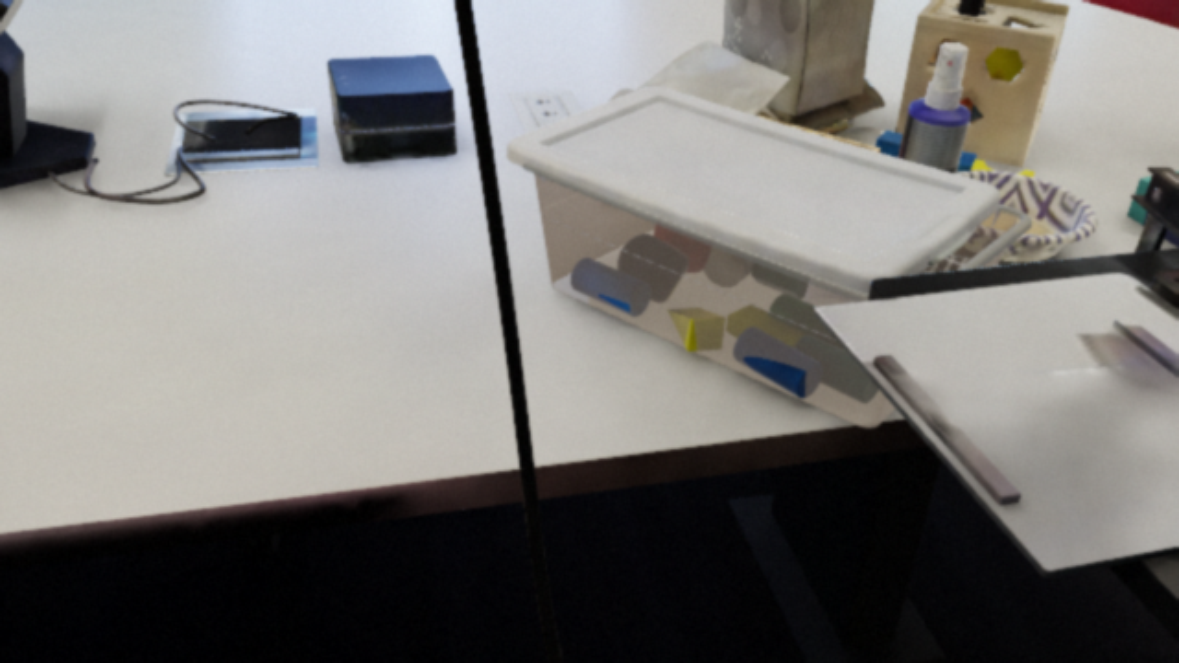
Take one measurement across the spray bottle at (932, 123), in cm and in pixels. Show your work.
True span ≈ 5.1 cm
Edges: (906, 117), (966, 132)
Span in the image = sqrt((966 - 906)^2 + (132 - 117)^2) = 62 px
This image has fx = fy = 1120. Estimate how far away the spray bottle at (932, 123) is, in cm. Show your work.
Distance from the camera = focal length * true span / span in the image = 1120 * 5.1 / 62 = 92.1 cm
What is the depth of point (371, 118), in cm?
111.7
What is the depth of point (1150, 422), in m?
0.542
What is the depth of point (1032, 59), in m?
1.145
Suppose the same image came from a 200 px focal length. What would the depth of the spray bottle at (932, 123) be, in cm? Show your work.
Distance from the camera = focal length * true span / span in the image = 200 * 5.1 / 62 = 16.5 cm
